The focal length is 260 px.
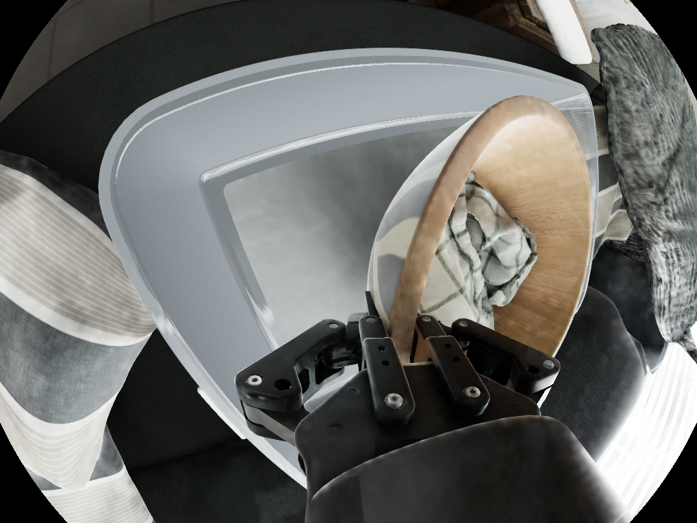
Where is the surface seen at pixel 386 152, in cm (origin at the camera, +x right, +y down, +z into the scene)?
(4.6, -13.0, 29.5)

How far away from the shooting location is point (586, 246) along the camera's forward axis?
22.4cm

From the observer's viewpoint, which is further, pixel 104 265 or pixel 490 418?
pixel 104 265

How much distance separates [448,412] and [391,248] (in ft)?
0.279

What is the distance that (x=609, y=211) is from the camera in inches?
13.65

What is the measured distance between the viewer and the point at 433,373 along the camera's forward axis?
3.48 inches

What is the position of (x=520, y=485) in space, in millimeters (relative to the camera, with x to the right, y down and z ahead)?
(25, 32, 23)

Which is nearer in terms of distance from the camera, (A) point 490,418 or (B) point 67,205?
(A) point 490,418

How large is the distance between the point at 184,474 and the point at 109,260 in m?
0.355

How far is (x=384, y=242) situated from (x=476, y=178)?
0.573ft

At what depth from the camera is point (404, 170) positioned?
1.017 feet

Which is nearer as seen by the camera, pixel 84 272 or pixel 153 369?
pixel 84 272

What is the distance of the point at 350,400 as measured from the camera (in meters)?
0.075

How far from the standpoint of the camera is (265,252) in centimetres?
27.5

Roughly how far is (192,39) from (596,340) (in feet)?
2.392

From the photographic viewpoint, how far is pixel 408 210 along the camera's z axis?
126 mm

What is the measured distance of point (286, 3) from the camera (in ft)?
0.658
